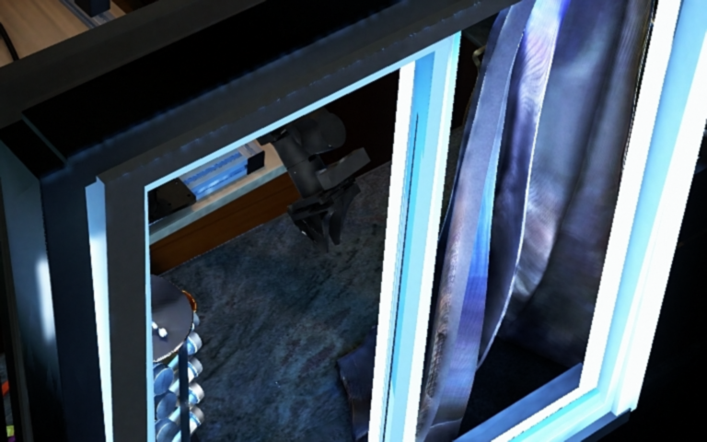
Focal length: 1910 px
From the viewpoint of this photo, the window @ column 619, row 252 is 2.71 meters away.
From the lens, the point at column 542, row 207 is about 2.75 meters away.
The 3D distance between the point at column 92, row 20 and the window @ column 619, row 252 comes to 1.39 meters.
